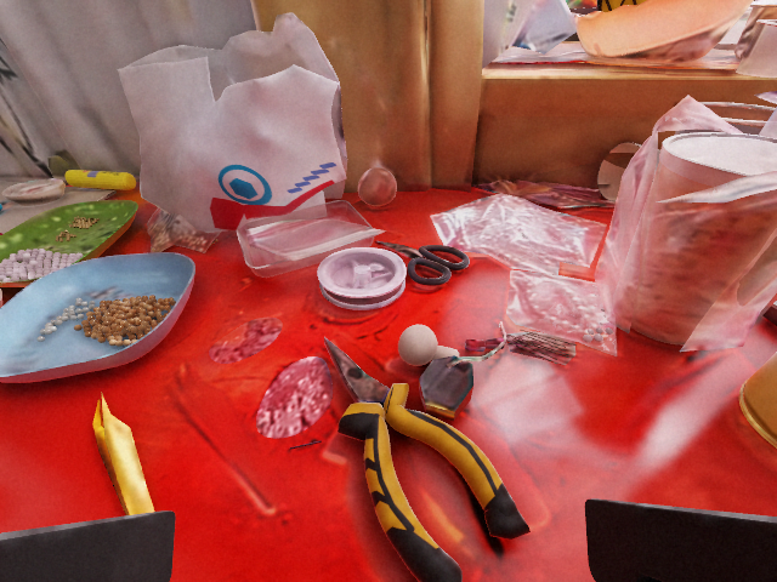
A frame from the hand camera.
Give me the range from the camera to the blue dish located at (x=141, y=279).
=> Around 315 millimetres.
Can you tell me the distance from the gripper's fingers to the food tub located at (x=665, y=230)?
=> Around 246 millimetres.
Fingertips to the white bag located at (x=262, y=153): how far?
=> Around 310 millimetres.
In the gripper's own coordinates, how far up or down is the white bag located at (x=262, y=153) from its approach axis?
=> 201 millimetres up.
